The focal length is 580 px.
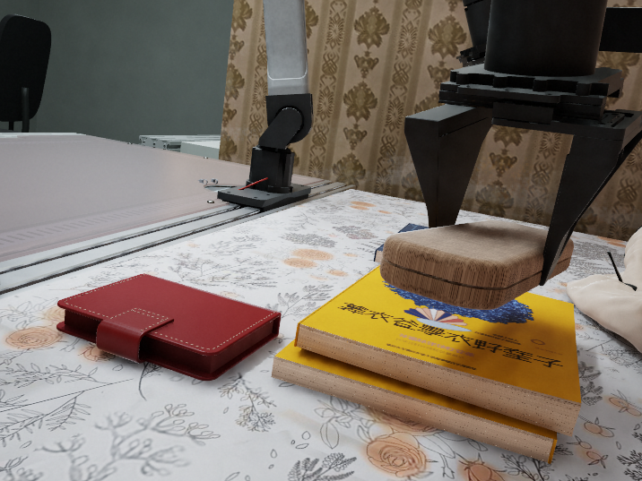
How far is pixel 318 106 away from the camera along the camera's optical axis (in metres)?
1.16

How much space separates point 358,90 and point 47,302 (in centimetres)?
86.2

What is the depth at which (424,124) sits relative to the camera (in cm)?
31.1

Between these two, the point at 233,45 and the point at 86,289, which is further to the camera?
the point at 233,45

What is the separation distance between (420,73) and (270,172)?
418 millimetres

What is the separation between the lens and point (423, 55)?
3.527 feet

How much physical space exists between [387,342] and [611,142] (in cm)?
14.3

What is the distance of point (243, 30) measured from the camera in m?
1.18

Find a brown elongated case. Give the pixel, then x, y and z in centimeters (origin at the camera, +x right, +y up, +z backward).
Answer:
(495, 274), at (7.2, -1.4, -24.1)

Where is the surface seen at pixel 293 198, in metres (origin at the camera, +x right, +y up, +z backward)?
(-0.041, 0.064, -0.883)

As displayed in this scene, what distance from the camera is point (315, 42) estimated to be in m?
1.14

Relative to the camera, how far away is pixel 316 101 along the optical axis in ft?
3.79

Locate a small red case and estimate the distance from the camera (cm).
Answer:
[129, 312], 32.4 cm

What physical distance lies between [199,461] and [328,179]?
0.97 metres

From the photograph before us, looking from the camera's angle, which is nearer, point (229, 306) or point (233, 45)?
point (229, 306)

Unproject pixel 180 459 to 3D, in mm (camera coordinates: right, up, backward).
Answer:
(-56, -88, -233)

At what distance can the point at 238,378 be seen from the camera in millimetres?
305

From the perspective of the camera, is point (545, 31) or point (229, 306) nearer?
point (545, 31)

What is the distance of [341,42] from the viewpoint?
1.12m
